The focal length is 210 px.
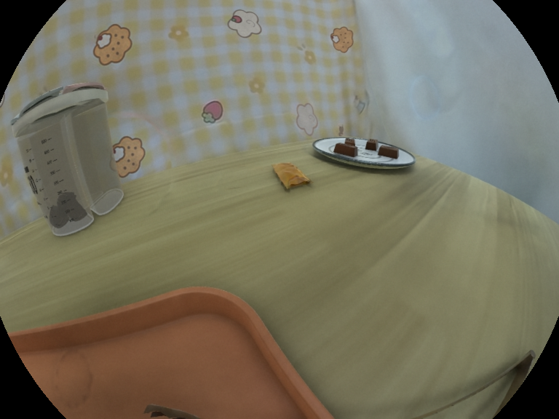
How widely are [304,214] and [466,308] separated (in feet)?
0.470

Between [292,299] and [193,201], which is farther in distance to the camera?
[193,201]

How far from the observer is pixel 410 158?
0.977 ft

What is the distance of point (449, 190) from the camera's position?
8.41 inches

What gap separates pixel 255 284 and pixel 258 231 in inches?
1.99

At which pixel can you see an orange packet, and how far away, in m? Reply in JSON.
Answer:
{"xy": [289, 172], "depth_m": 0.228}

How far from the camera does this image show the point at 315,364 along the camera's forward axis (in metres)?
0.069

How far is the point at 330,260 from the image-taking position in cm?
12.5

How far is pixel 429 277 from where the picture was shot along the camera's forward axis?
0.102m

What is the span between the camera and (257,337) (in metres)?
0.070

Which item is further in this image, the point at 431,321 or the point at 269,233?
the point at 269,233

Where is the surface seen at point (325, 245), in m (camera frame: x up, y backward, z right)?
(-0.025, -0.137, 0.032)

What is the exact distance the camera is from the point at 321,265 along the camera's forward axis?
0.121m

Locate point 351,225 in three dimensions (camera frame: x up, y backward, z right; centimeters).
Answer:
(-1.3, -15.6, 5.7)

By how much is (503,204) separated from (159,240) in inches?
17.13

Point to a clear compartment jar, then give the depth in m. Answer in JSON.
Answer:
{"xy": [72, 132], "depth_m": 0.125}

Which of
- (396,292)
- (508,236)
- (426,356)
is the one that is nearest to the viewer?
(426,356)

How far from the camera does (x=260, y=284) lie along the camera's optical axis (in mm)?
109

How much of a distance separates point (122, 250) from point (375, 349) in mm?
182

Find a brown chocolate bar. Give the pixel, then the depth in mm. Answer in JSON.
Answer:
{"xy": [350, 152], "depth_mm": 301}
